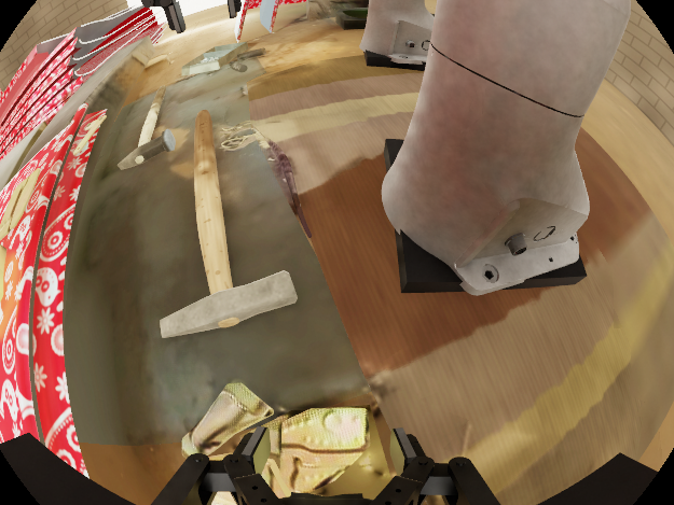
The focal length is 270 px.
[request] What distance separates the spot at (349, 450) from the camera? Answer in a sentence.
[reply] The camera sees the spot at (349, 450) at a depth of 144 millimetres.
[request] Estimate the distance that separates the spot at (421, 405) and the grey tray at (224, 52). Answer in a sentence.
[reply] The estimated distance from the grey tray at (224, 52) to the spot at (421, 405) is 784 millimetres.
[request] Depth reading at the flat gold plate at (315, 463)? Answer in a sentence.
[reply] Looking through the camera, the flat gold plate at (315, 463) is about 139 millimetres away.
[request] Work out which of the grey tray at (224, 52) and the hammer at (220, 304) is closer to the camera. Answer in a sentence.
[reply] Of the two, the grey tray at (224, 52) and the hammer at (220, 304), the one nearest the camera is the hammer.
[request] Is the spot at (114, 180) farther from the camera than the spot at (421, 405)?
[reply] Yes.
